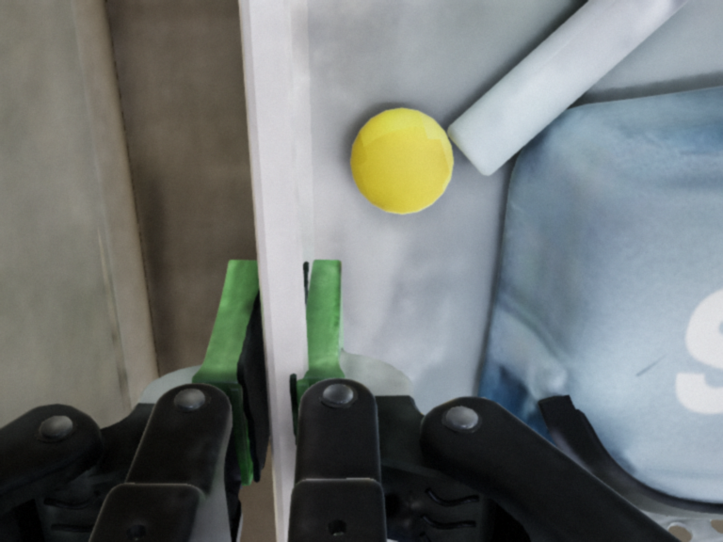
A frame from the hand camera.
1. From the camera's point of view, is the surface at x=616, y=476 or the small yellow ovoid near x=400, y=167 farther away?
The surface at x=616, y=476
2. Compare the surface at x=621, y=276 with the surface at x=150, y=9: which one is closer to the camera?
The surface at x=621, y=276
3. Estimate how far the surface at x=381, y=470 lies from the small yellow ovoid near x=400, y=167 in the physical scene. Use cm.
8.0 centimetres
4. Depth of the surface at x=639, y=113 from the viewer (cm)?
18.4 centimetres
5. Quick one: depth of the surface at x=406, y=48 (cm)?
18.7 centimetres
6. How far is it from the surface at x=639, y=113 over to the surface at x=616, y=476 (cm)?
9.1 centimetres
